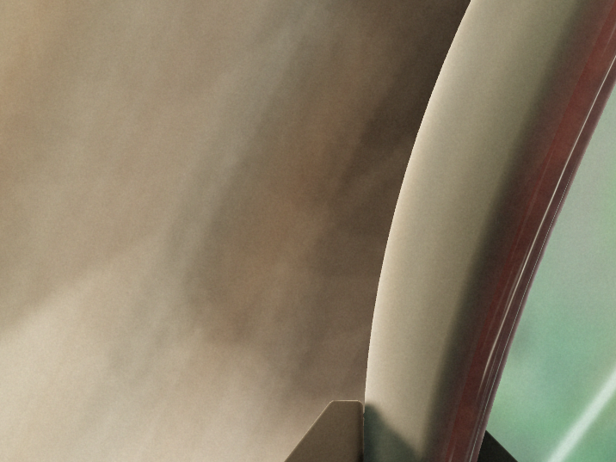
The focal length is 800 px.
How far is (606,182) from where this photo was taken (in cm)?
14.2

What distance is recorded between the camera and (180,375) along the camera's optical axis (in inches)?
5.31

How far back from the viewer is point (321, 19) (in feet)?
0.408

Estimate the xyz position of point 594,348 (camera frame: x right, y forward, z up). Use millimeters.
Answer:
(60, 165, -25)

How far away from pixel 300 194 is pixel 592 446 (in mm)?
92

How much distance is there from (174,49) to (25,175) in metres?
0.026

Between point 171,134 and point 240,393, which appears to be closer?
point 171,134

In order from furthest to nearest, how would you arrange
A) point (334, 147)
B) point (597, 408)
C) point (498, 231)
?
point (597, 408)
point (334, 147)
point (498, 231)

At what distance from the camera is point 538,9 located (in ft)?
0.196

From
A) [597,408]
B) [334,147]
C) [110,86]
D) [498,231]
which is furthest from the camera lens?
[597,408]

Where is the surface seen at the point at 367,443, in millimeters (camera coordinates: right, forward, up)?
(6, 86, -23)

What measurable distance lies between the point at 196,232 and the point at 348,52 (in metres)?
0.038

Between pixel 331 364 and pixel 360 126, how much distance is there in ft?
0.165

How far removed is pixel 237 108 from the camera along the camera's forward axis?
0.396 ft

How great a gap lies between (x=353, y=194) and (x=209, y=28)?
0.045m

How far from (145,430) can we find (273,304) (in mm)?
30

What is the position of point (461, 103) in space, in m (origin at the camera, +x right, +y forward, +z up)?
(0.013, 0.069, 0.011)

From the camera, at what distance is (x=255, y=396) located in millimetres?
150

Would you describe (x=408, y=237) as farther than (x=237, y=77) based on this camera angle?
No

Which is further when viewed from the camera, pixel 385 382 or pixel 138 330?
pixel 138 330

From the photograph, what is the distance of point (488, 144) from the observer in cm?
6.1

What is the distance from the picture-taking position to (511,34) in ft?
0.206

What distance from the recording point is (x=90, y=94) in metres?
0.105
